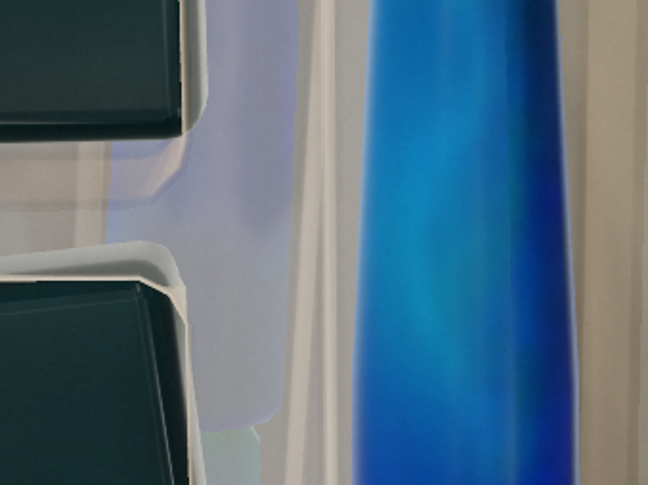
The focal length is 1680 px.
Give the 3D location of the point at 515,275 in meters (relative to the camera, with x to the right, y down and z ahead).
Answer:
(0.011, 0.002, 0.096)

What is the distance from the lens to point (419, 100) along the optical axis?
0.313 feet

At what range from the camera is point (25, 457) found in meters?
0.101

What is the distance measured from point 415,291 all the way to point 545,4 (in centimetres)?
1.8

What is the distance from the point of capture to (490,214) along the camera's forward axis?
9.5cm

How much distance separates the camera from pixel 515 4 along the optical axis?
0.310 ft

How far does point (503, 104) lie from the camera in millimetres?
95

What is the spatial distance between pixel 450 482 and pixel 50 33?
0.114 feet

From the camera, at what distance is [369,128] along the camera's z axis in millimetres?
99

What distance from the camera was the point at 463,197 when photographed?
0.095m

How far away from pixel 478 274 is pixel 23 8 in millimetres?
30

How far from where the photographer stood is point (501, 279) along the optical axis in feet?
0.315

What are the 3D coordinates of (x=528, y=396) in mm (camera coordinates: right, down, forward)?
(12, 9, 97)

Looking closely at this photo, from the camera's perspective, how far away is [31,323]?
0.099 m

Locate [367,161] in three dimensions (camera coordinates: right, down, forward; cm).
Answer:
(0.3, -0.5, 10.0)
